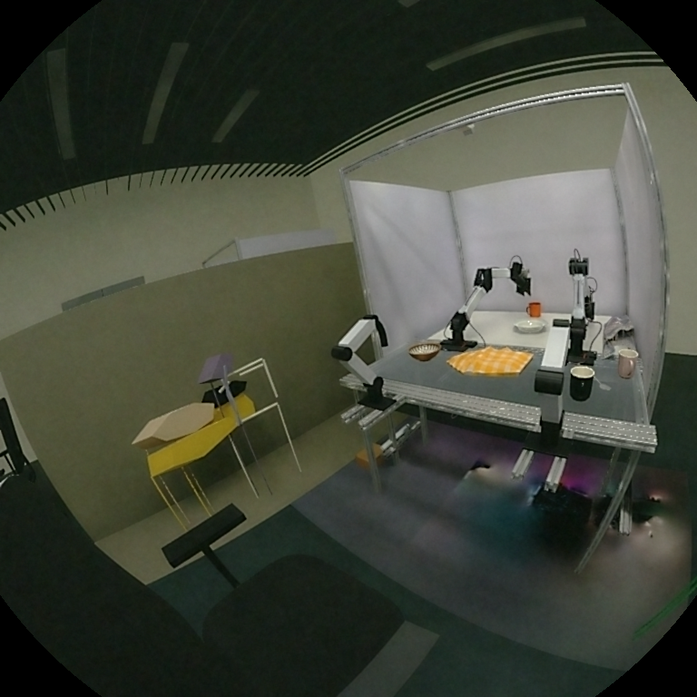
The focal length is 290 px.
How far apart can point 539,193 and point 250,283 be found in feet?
6.801

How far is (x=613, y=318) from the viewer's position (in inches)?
46.11

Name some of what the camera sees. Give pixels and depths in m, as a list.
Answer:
- black cup (580,379): 0.694 m
- pink cup (624,364): 0.710 m

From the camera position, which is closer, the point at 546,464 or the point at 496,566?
the point at 496,566

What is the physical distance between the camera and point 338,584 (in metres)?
0.620

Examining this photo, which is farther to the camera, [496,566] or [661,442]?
[661,442]

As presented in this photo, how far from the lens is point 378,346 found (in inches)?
60.56

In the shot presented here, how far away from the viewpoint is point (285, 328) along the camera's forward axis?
7.170 ft

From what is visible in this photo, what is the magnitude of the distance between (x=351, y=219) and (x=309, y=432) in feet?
5.646

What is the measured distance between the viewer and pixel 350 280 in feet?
8.502

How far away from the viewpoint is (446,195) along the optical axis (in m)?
1.897

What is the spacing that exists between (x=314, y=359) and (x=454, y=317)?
1282mm

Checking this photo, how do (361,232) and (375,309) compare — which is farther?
(375,309)

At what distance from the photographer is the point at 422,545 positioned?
3.724 feet

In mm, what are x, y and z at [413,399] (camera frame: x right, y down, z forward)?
(240, 190, 1060)

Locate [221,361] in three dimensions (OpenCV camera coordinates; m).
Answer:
(-0.658, 0.068, 1.432)

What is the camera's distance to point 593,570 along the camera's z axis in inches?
25.97

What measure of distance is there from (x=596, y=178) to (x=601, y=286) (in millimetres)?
688
